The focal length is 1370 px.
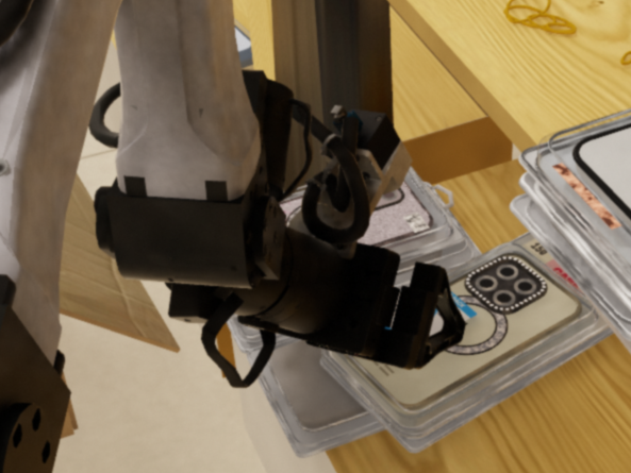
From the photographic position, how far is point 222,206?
0.65 metres

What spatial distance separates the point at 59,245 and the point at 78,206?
919 mm

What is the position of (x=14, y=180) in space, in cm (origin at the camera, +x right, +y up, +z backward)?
(-8.6, 1.6, -39.0)

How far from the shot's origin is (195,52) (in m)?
0.60

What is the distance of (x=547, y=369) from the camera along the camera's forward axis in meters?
0.91

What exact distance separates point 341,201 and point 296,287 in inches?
2.54

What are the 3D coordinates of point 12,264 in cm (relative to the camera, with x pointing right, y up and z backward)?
(-8.3, -0.8, -37.7)

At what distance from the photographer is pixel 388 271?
798 mm

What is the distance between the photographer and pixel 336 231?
2.603 ft

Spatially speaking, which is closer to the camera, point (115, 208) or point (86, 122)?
point (86, 122)

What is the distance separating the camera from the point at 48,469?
1.268 ft

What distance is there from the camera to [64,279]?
1.15 m

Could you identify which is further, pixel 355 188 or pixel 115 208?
pixel 355 188

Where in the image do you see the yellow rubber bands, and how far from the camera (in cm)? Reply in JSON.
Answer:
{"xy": [510, 18], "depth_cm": 76.5}

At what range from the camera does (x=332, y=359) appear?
0.91 meters

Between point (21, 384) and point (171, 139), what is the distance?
0.883ft

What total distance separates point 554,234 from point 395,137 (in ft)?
0.76
